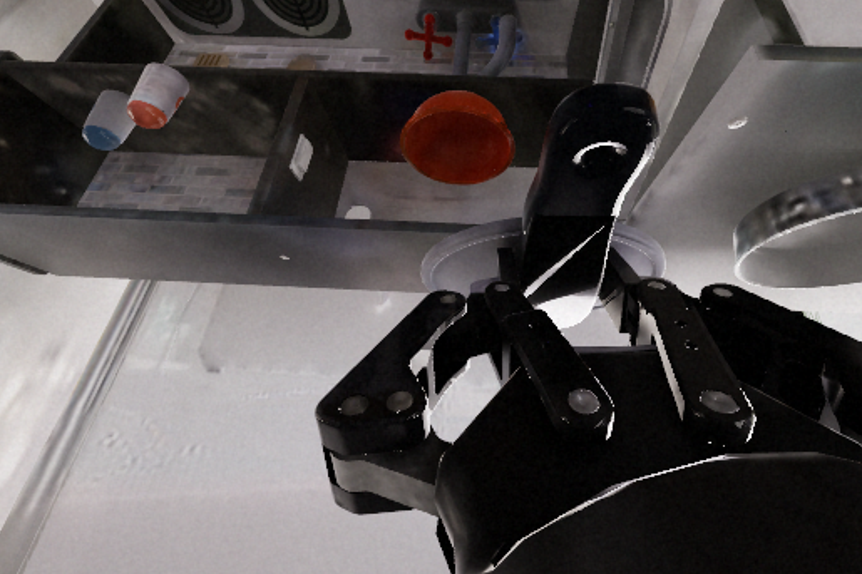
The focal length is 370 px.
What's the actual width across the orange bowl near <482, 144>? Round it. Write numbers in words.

Ten centimetres.

